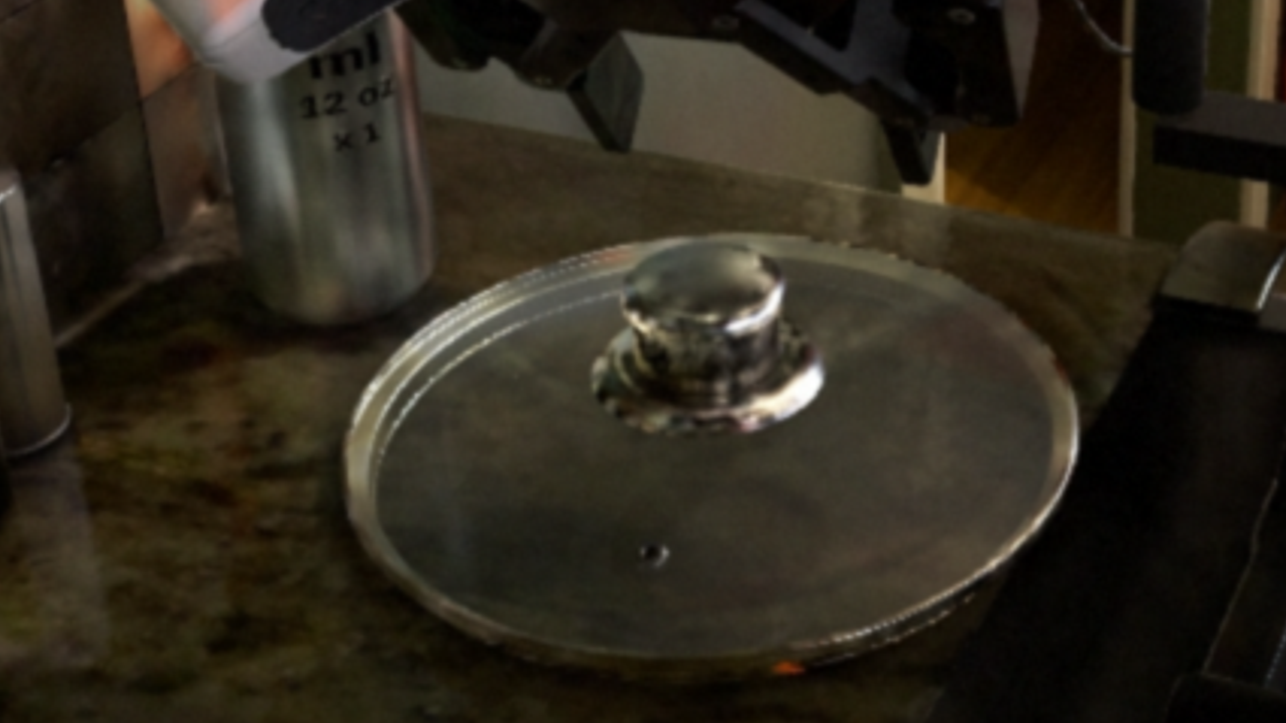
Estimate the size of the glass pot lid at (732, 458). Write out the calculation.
True size ≈ 18.9 cm
Edge pixels: (341, 458), (1077, 458)
Size in the image = 1077 − 341 = 736 px
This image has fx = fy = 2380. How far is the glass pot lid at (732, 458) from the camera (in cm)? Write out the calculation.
Distance = focal length × true size / size in the image = 2380 × 18.9 / 736 = 61.1 cm
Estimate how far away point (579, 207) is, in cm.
75.8
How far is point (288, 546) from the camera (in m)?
0.604
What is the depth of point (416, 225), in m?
0.697
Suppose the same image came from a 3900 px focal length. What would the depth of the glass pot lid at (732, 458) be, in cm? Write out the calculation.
Distance = focal length × true size / size in the image = 3900 × 18.9 / 736 = 100.1 cm
